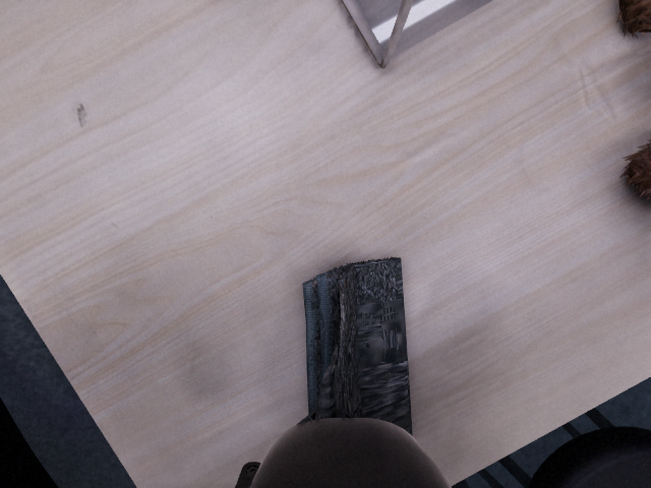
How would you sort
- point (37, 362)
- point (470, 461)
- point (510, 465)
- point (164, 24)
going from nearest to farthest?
point (164, 24) → point (470, 461) → point (510, 465) → point (37, 362)

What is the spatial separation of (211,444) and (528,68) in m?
0.367

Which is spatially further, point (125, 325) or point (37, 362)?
point (37, 362)

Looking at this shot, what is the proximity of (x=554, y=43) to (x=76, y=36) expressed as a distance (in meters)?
0.340

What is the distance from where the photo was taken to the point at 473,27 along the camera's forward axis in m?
0.199

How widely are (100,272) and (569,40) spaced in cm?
38.1

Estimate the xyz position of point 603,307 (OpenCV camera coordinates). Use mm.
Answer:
(213, 49, 212)

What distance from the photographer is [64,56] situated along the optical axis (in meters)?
0.194

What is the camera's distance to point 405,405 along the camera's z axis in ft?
0.673

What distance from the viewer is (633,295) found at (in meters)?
0.212

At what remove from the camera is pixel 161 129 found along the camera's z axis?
19.8 centimetres

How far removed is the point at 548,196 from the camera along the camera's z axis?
0.207m

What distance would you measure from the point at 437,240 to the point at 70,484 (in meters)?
1.295

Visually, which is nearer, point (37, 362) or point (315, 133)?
point (315, 133)

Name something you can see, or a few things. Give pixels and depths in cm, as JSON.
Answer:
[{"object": "grey folded cloth", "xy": [371, 328], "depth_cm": 19.4}]

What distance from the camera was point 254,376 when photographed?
21.0 cm

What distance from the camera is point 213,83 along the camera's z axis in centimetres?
19.7

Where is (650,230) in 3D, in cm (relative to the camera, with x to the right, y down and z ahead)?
(24.6, -1.0, 21.0)
